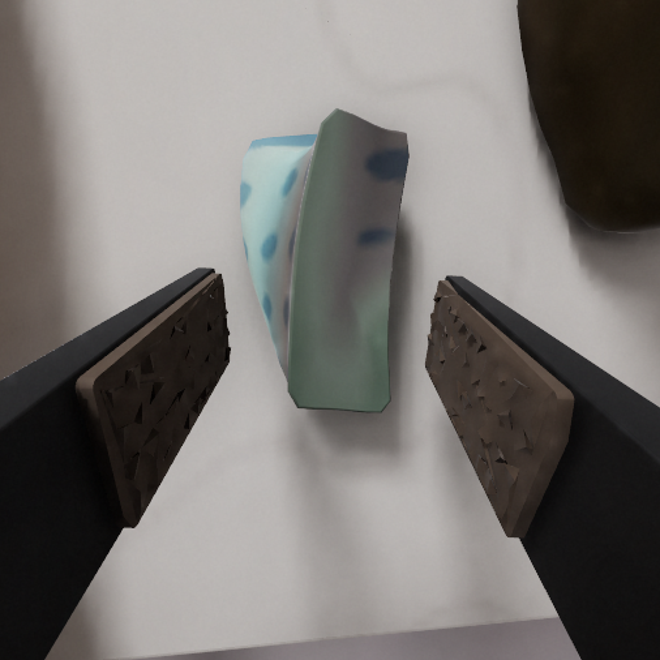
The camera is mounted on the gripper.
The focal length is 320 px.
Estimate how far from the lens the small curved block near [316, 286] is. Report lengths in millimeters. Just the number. 88
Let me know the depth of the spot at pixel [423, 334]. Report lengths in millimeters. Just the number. 124
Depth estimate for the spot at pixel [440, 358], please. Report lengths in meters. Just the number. 0.073
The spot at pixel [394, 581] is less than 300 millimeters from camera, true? yes
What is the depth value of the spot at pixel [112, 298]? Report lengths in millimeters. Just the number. 121
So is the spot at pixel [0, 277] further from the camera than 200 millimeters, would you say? no
